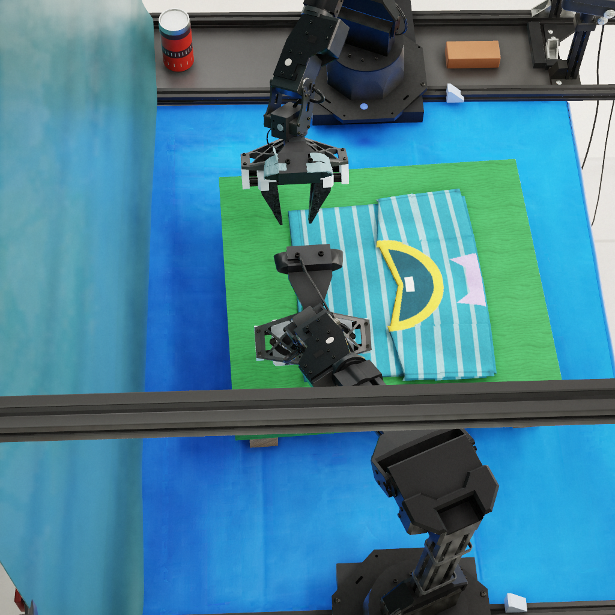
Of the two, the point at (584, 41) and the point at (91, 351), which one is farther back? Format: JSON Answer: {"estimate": "point at (584, 41)"}
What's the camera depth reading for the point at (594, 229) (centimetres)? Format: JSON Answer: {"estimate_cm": 286}
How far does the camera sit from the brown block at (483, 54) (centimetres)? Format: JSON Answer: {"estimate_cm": 212}
